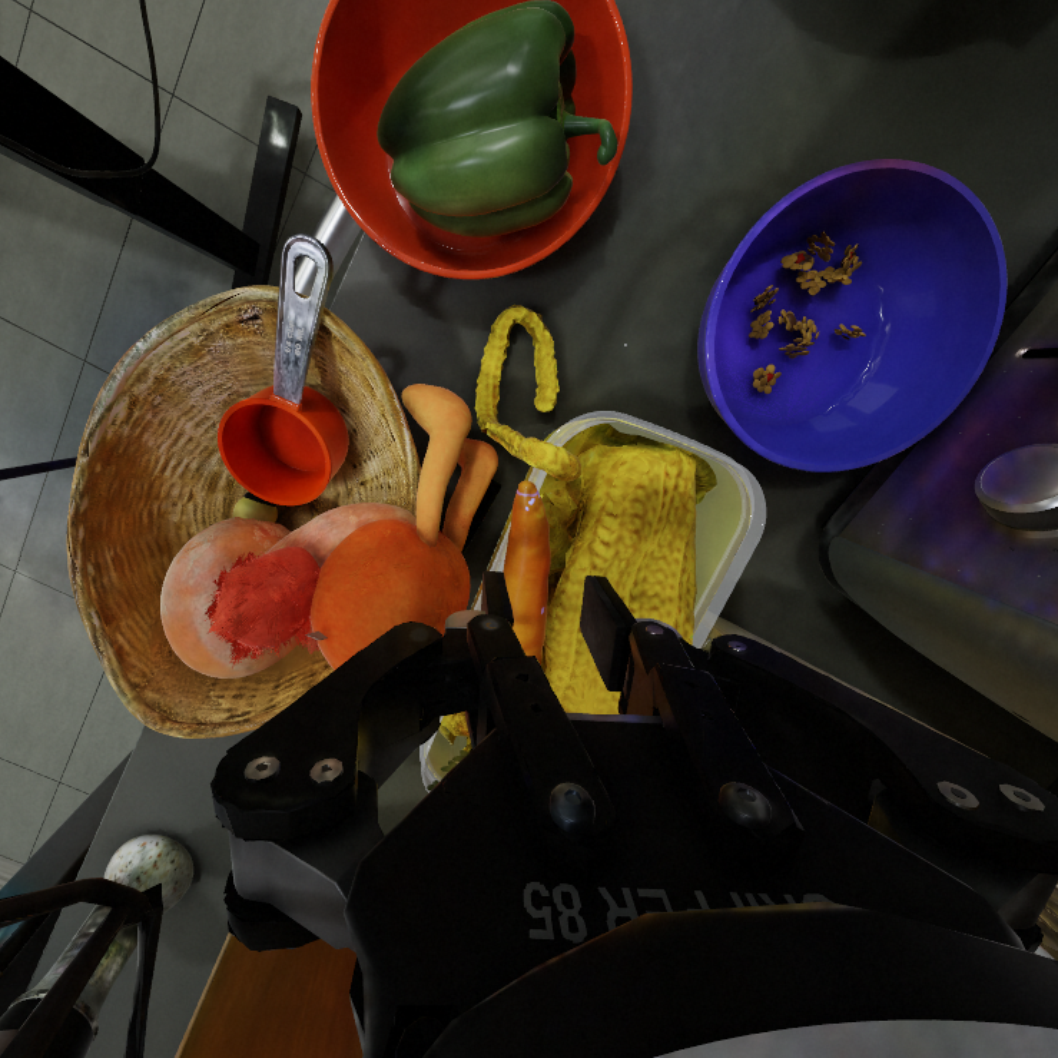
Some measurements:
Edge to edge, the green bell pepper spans 8.9 centimeters.
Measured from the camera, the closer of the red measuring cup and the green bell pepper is the green bell pepper.
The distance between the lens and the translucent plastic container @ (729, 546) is 24.0 centimeters.
